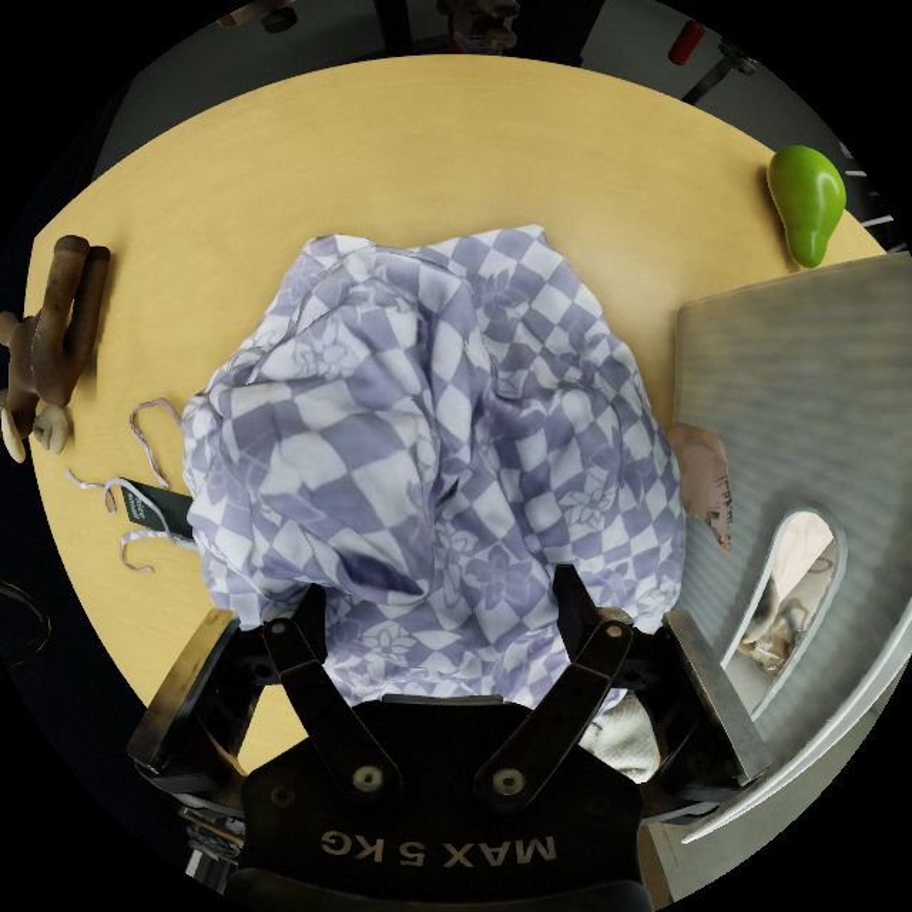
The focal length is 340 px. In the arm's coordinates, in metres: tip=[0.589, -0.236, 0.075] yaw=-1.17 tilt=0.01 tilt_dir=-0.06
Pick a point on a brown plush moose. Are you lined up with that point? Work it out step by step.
Brown plush moose: at (86, 349)
Where the gripper would land: (450, 524)
Error right in the picture ≈ -0.276 m
Error up in the picture ≈ 0.127 m
Picture right, in the arm's axes = (cos(yaw), sin(yaw)) = (cos(-1.17), sin(-1.17)) = (0.390, -0.921)
Picture up, in the arm's axes = (-sin(yaw), cos(yaw)) = (0.921, 0.390)
Move = error right · picture right + error up · picture up = -0.276 · (0.390, -0.921) + 0.127 · (0.921, 0.390) = (0.009, 0.304) m
Target = tip + move = (0.589, -0.236) + (0.009, 0.304) = (0.598, 0.068) m
Distance to move = √(0.009² + 0.304²) = 0.304 m
Lined up (within 0.02 m)? 0.304 ≥ 0.02, so no
